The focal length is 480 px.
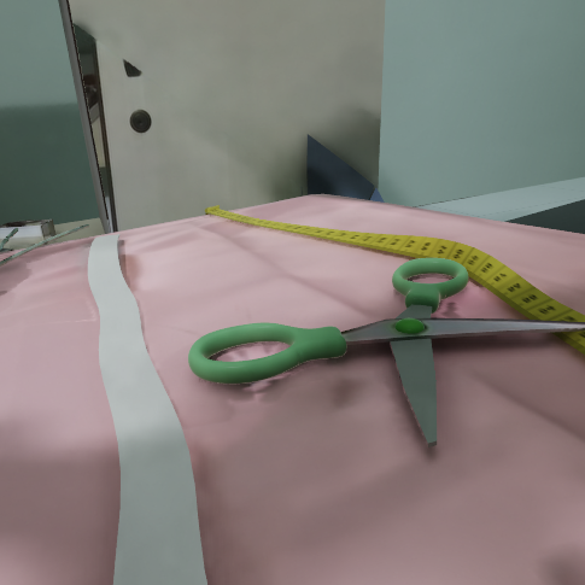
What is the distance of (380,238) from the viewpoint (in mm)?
260

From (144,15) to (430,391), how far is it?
0.606 meters

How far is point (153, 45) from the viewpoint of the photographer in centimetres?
58.1

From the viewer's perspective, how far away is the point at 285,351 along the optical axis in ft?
0.464

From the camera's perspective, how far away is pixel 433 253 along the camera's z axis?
22.9cm

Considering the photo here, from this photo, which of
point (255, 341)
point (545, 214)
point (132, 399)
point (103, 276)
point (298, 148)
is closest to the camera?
point (132, 399)

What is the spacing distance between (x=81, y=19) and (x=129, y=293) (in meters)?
0.485

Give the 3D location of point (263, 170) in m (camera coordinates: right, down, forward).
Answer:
(-0.042, -0.174, 0.685)

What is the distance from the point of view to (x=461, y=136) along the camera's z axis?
6.078 feet

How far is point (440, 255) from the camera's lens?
0.226 metres

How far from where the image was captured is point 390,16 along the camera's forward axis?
5.211 feet

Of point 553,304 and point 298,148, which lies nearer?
point 553,304

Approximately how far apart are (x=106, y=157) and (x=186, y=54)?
0.162 metres

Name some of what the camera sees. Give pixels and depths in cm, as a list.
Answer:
- white strip [163,574]: 7.8 cm
- green handled scissors [421,298]: 17.4 cm

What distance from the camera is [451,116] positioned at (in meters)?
1.806

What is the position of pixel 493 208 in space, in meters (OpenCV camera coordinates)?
(0.731, -0.306, 1.740)

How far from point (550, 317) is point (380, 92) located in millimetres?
633

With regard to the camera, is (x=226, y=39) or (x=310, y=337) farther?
(x=226, y=39)
